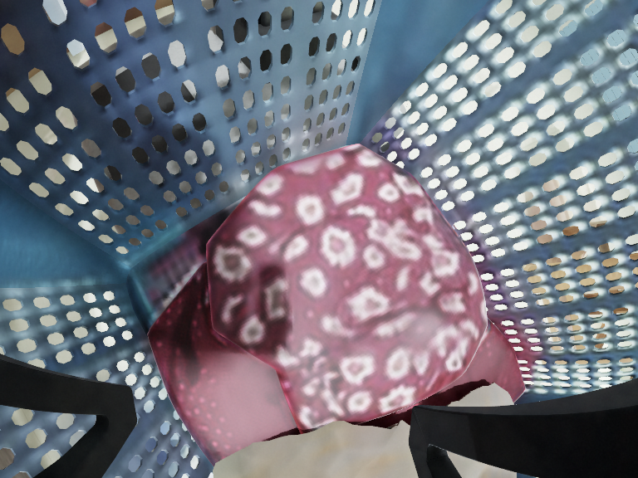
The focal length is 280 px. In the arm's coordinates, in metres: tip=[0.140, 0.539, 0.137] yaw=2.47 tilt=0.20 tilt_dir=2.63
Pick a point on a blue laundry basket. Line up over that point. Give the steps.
Blue laundry basket: pixel (416, 44)
Where the gripper would land: (260, 339)
Gap right in the image ~ 0.105 m
Gap up in the image ~ 0.226 m
Image right, in the arm's axes = (cos(yaw), sin(yaw)) = (cos(2.47), sin(2.47)) = (-0.783, 0.622)
Image up, in the arm's axes = (-sin(yaw), cos(yaw)) = (-0.622, -0.783)
Move = gap right * image right + gap up * image up = 0.105 * (-0.783, 0.622) + 0.226 * (-0.622, -0.783) = (-0.223, -0.112) m
New position = tip + move = (0.140, 0.539) + (-0.223, -0.112) = (-0.083, 0.427) m
Distance to move = sqrt((-0.223)**2 + (-0.112)**2) = 0.250 m
Lined up already (within 0.02 m)? 0.250 >= 0.02, so no
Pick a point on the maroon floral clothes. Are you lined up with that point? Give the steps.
Maroon floral clothes: pixel (349, 226)
Where the gripper would land: (260, 339)
Gap right in the image ~ 0.073 m
Gap up in the image ~ 0.095 m
Image right, in the arm's axes = (cos(yaw), sin(yaw)) = (cos(2.47), sin(2.47)) = (-0.783, 0.622)
Image up, in the arm's axes = (-sin(yaw), cos(yaw)) = (-0.622, -0.783)
Move = gap right * image right + gap up * image up = 0.073 * (-0.783, 0.622) + 0.095 * (-0.622, -0.783) = (-0.116, -0.029) m
New position = tip + move = (0.140, 0.539) + (-0.116, -0.029) = (0.024, 0.510) m
Distance to move = sqrt((-0.116)**2 + (-0.029)**2) = 0.120 m
Lined up (within 0.02 m)? 0.120 >= 0.02, so no
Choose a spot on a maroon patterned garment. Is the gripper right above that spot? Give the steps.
Maroon patterned garment: pixel (226, 376)
Where the gripper would land: (260, 339)
Gap right in the image ~ -0.029 m
Gap up in the image ~ -0.034 m
Image right, in the arm's axes = (cos(yaw), sin(yaw)) = (cos(2.47), sin(2.47)) = (-0.783, 0.622)
Image up, in the arm's axes = (-sin(yaw), cos(yaw)) = (-0.622, -0.783)
Move = gap right * image right + gap up * image up = -0.029 * (-0.783, 0.622) + (-0.034) * (-0.622, -0.783) = (0.044, 0.009) m
New position = tip + move = (0.140, 0.539) + (0.044, 0.009) = (0.184, 0.548) m
Distance to move = sqrt(0.044**2 + 0.009**2) = 0.045 m
Lined up (within 0.02 m)? 0.045 >= 0.02, so no
